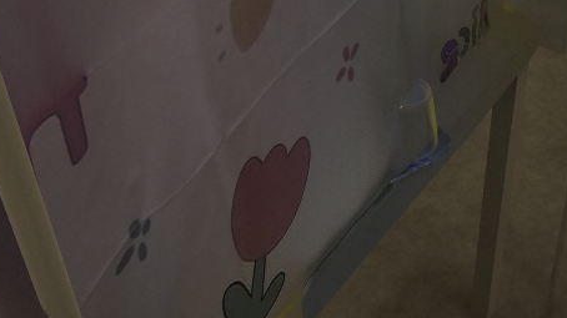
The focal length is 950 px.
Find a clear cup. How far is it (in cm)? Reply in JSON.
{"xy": [411, 111], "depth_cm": 123.0}
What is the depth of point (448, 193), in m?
2.263
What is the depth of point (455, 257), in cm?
211.6
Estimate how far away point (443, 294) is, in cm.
203.9
